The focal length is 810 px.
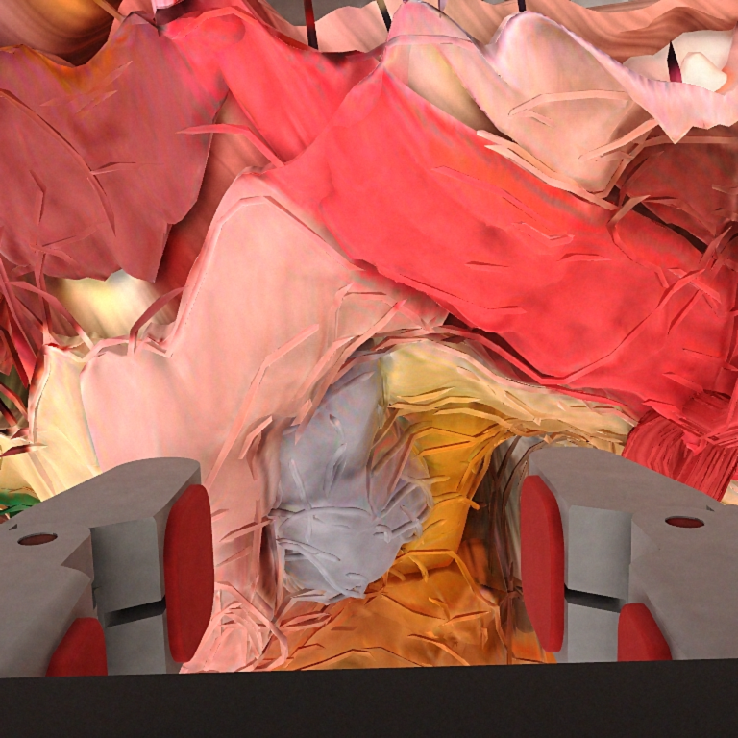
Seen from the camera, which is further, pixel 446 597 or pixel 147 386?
pixel 446 597

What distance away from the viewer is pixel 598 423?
28.2cm

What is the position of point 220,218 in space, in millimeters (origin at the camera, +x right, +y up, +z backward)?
(-41, 41, -224)

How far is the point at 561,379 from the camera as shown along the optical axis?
0.239 meters

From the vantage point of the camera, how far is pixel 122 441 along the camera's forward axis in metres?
0.229

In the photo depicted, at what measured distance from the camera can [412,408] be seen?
0.269m

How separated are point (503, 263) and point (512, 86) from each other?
0.046 meters

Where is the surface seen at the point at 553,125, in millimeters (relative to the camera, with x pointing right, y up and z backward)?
(49, 65, -217)

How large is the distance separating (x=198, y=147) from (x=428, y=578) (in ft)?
0.585

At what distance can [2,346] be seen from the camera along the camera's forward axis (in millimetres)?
270

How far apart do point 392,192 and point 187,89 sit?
7.1cm

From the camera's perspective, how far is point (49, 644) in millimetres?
97

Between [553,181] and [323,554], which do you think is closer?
[553,181]

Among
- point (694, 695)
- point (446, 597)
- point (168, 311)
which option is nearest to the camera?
point (694, 695)

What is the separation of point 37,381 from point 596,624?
0.177 meters

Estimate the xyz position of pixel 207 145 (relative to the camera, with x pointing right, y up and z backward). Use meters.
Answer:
(-0.046, 0.063, -0.231)

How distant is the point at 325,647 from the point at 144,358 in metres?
0.140

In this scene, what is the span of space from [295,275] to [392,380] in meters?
0.054

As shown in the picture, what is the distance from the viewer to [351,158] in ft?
0.688

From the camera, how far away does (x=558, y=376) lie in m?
0.243

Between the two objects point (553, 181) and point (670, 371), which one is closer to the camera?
point (553, 181)

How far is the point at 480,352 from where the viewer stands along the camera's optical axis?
0.248 m

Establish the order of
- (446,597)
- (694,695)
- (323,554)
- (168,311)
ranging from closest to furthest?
(694,695) < (168,311) < (323,554) < (446,597)
